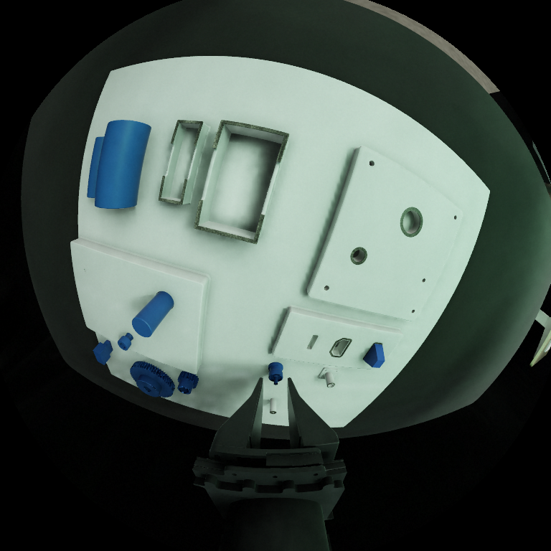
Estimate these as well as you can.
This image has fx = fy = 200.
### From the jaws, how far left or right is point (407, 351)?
About 15.0 cm right, I think.

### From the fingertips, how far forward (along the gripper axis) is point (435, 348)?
3.4 cm or so.

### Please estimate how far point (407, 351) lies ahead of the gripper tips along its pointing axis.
Estimated 2.3 cm.

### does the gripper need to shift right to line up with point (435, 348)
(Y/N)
Y

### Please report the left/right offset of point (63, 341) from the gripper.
Probably 39.2 cm left.

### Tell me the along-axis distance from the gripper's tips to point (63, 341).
4.5 cm in the pointing direction.

